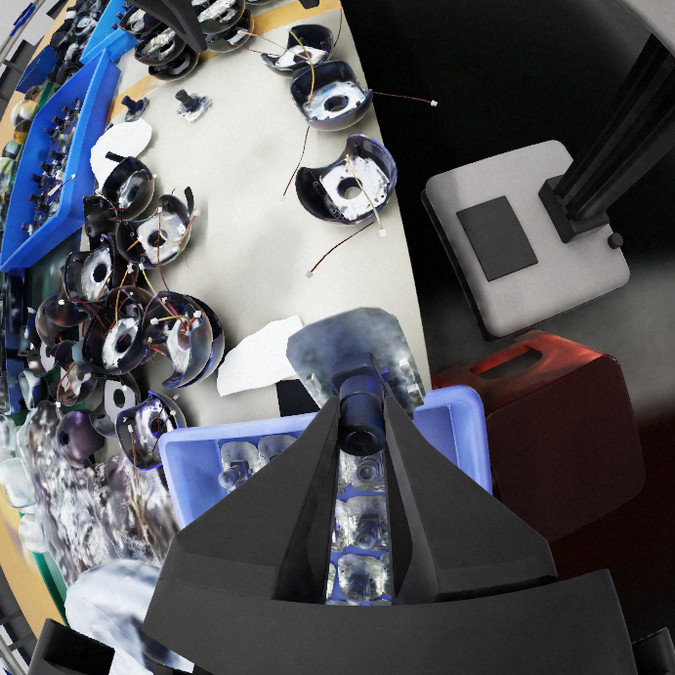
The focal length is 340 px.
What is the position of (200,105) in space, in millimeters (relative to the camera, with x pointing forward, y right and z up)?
(359, -182, 310)

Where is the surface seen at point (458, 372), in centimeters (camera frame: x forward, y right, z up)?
(86.5, 32.0, -9.2)

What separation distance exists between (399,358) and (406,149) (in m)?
1.157

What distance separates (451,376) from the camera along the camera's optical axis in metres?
0.860

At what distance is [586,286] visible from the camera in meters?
0.713

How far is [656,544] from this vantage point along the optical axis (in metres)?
0.718

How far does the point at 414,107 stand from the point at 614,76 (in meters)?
0.995

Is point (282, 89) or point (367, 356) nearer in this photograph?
point (367, 356)

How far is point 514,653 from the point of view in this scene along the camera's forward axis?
0.026 meters

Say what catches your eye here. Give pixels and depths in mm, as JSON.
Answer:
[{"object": "board", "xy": [359, 340], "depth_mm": 121}, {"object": "black housing", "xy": [320, 94], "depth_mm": 299}]

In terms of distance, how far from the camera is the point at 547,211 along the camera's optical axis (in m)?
0.739

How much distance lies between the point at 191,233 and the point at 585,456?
26.35 inches

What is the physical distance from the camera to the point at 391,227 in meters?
0.293

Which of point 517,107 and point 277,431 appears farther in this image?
point 517,107

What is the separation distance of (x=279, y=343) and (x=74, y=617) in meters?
0.506

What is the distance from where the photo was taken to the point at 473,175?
31.56 inches

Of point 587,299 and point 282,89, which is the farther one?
point 587,299

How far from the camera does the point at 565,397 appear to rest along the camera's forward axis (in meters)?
0.468
